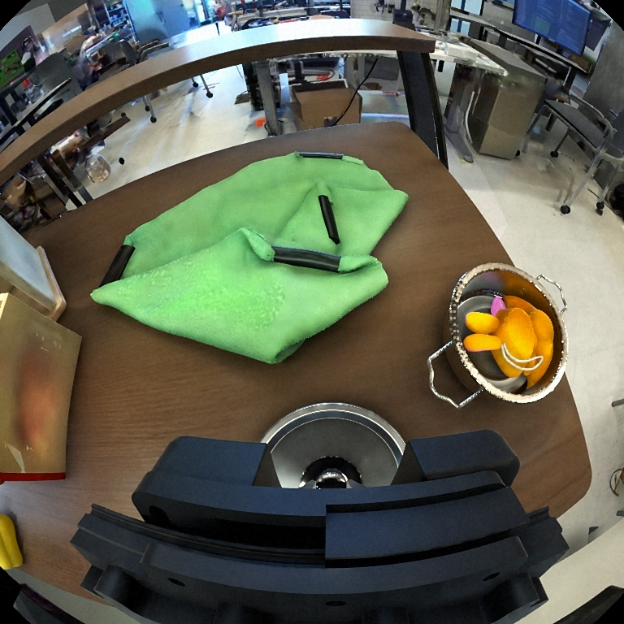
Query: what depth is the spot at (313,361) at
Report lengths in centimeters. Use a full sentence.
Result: The camera is separated from the spot at (313,361) by 19 cm.
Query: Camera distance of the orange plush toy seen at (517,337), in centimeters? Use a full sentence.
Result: The distance from the camera to the orange plush toy seen at (517,337) is 15 cm.
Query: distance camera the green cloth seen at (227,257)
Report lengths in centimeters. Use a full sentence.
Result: The range from the camera to the green cloth seen at (227,257) is 21 cm.
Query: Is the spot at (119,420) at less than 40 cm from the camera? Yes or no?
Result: yes
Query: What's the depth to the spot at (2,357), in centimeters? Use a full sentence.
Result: The spot at (2,357) is at a depth of 11 cm.
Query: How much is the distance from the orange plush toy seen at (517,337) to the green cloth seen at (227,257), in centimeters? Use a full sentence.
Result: The real-world distance between the orange plush toy seen at (517,337) and the green cloth seen at (227,257) is approximately 21 cm.
